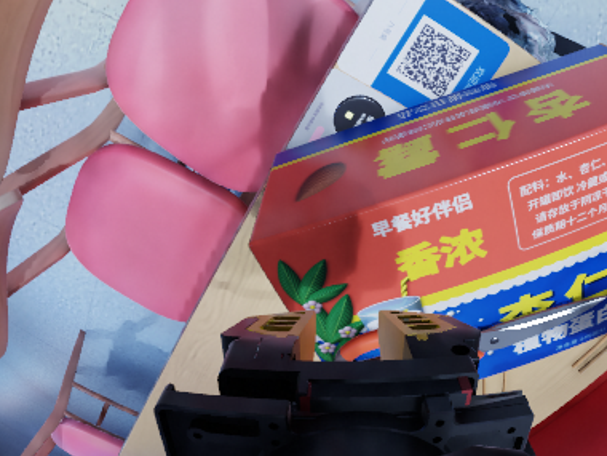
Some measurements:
Query: How far off is the wooden chair at (141, 200) from whoever took this picture?
Options: 81.3 centimeters | 173.5 centimeters
Result: 81.3 centimeters
Query: How far away does the surface at (253, 48) sit from the point where this was shot?
Options: 112.9 centimeters | 63.3 centimeters
Result: 63.3 centimeters
Query: does the surface at (285, 288) exceed 70 centimeters in distance from the camera
Options: Yes | No
Result: No
Query: The surface at (376, 383) — depth?
Options: 11.2 centimeters | 5.4 centimeters
Result: 11.2 centimeters
Query: How much distance separates the camera from the surface at (460, 426)?
Options: 4.8 centimeters | 10.0 centimeters
Result: 10.0 centimeters
